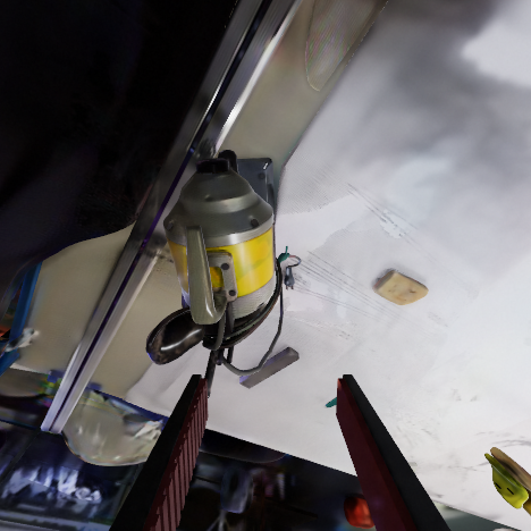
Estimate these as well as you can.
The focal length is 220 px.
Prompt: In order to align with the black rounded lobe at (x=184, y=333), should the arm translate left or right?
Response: left

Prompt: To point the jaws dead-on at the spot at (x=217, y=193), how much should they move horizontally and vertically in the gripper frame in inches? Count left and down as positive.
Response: 1.7, -4.2

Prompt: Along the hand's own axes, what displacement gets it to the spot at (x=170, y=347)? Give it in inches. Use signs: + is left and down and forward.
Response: 3.2, 0.7, 2.5

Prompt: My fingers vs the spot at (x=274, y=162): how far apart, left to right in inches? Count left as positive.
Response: -0.6

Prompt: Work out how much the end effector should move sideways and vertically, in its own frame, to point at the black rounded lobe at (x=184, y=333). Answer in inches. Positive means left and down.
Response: 2.8, 0.4

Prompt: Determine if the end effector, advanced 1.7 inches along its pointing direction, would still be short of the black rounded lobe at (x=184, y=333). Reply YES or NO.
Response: YES

